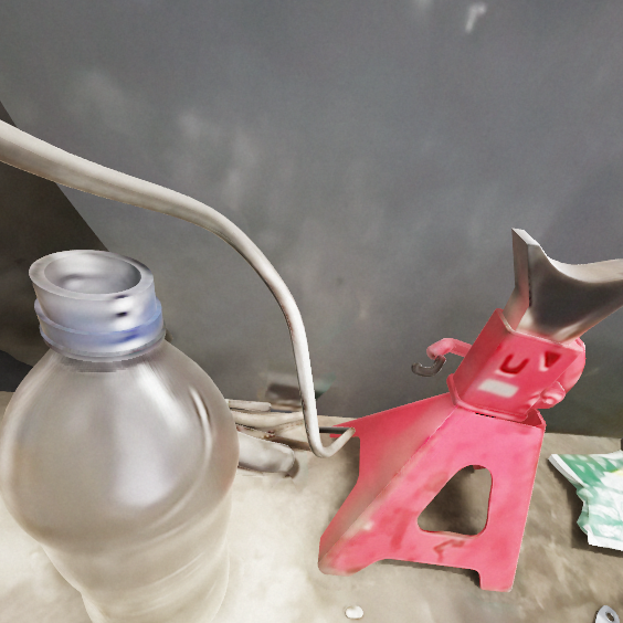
hey which is further back, the red jack stand near <454, 426> or the surface at <38, 383>
Answer: red jack stand near <454, 426>
How much further away from here is the surface at <245, 270> than the surface at <357, 126>? Report lengths in inches. Digits only.
Answer: 2.0
Quick one: depth of the translucent plastic bottle near <108, 486>? Report lengths in inches. Digits only.
Answer: 4.4
What is the depth value of the surface at <340, 35>? Report lengths in inches. Digits only.
Answer: 10.6
